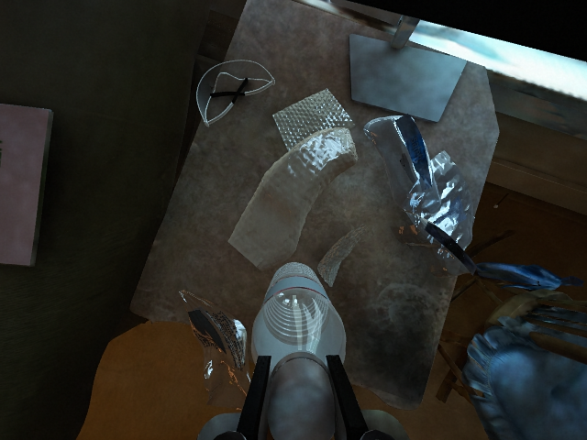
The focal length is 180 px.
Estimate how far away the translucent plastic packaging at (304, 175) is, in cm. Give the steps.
Real size ≈ 25.8 cm
Endpoints: (247, 258), (338, 127)
Size in pixels = √((338 - 247)² + (258 - 127)²) = 160 px
Depth = focal length × real size / size in pixels = 180 × 25.8 / 160 = 29.0 cm
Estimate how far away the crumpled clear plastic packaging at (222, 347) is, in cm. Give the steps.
Real size ≈ 7.4 cm
Endpoints: (203, 352), (247, 342)
Size in pixels = √((247 - 203)² + (352 - 342)²) = 45 px
Depth = focal length × real size / size in pixels = 180 × 7.4 / 45 = 29.6 cm
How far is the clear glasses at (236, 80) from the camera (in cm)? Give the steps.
Real size ≈ 12.7 cm
Endpoints: (198, 105), (260, 65)
Size in pixels = √((260 - 198)² + (105 - 65)²) = 74 px
Depth = focal length × real size / size in pixels = 180 × 12.7 / 74 = 30.9 cm
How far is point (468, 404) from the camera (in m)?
0.839
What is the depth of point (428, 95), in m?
0.343
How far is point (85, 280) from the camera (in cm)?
24.0
